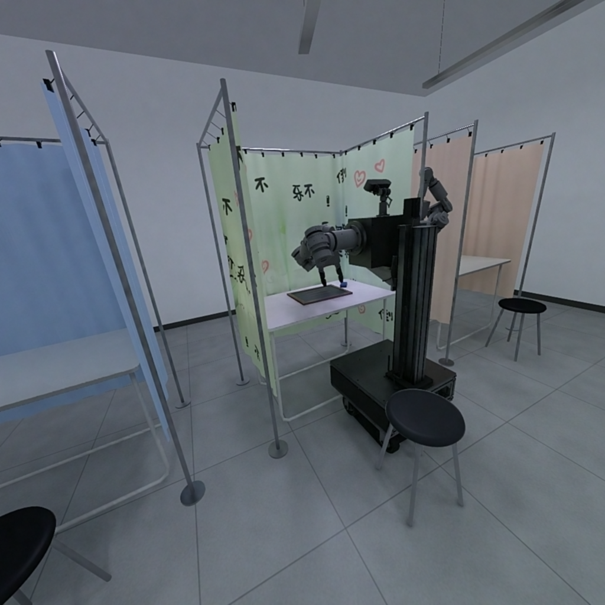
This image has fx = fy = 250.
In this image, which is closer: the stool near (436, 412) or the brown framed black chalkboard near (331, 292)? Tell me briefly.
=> The nearer one is the stool.
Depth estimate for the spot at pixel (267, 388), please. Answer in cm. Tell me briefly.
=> That's 133.1 centimeters.
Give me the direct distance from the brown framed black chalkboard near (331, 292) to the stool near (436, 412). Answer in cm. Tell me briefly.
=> Close to 104.4 centimeters.
